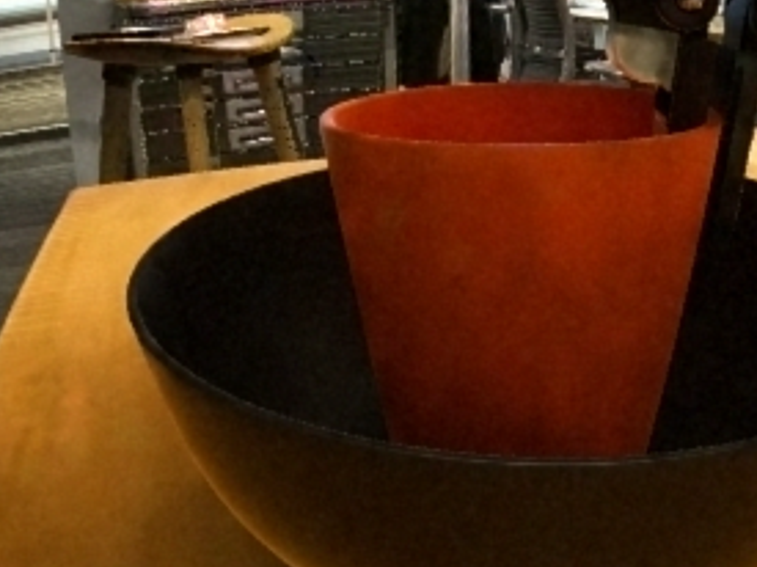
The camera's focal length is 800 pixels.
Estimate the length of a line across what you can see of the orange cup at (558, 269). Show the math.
Actual size ≈ 6.3 cm
Edges: (350, 269), (690, 269)
Apparent size = 690 − 350 = 340 px
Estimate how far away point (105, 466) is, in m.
0.204
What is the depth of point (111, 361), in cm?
26.3
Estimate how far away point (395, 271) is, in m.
0.137
